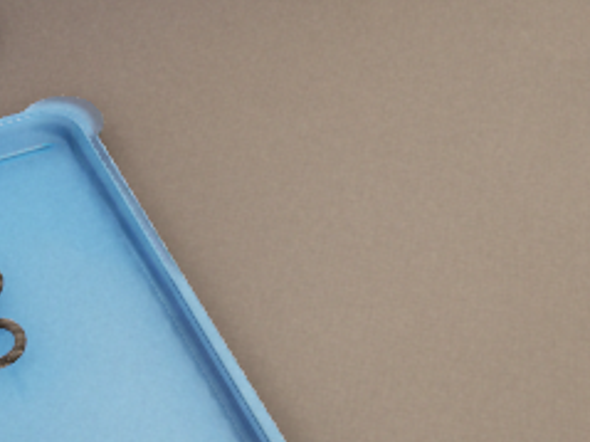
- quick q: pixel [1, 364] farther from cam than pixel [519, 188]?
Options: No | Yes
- No
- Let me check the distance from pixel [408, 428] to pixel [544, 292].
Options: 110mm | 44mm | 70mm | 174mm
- 70mm
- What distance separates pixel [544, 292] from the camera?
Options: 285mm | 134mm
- 285mm
